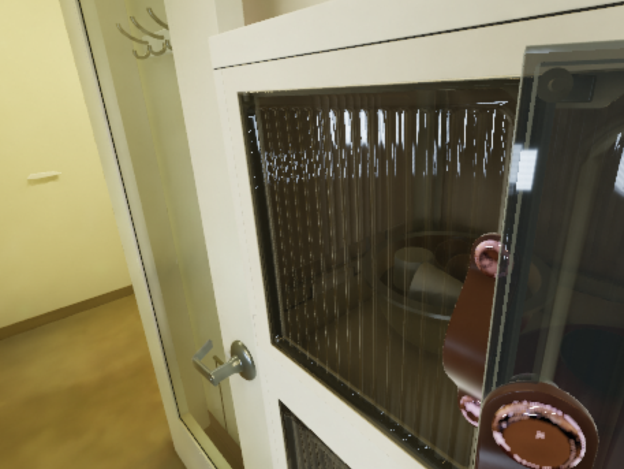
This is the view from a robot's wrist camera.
the spot at [395, 49] or the spot at [253, 63] nearer camera - The spot at [395, 49].
the spot at [322, 30] or the spot at [373, 434] nearer camera - The spot at [322, 30].
the spot at [550, 41] or the spot at [260, 6] nearer camera - The spot at [550, 41].
the spot at [276, 372] camera depth - 318 mm.
spatial distance the spot at [550, 41] to the spot at [253, 63] - 169 mm.
spatial distance the spot at [322, 30] to the spot at [395, 49] - 45 mm.
